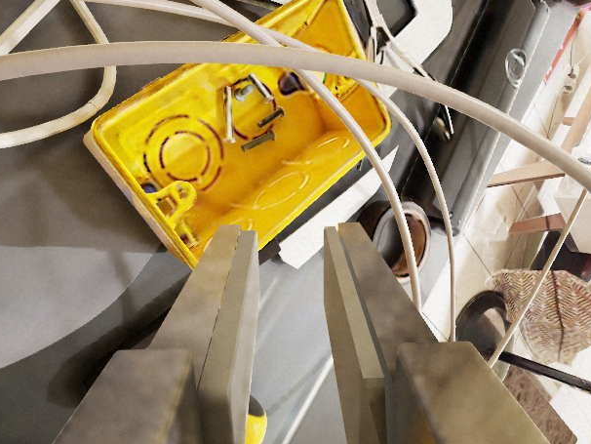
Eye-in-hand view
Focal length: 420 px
<question>From where the camera is, is the spot at (365, 203) the more distant one compared to the spot at (354, 72)? Return a boolean.</question>
<answer>true</answer>
<question>From where the camera is, is the spot at (555, 39) the more distant one compared to the spot at (177, 270)? Return a boolean.</question>
<answer>true</answer>
<question>From where the camera is, is the spot at (434, 364) the more distant one compared to the spot at (156, 240)? Return a boolean.</question>
<answer>false</answer>
<question>How distant is the spot at (336, 24) from the spot at (434, 364)? Report lengths in m. Leave out the unit.</question>
<answer>0.160</answer>
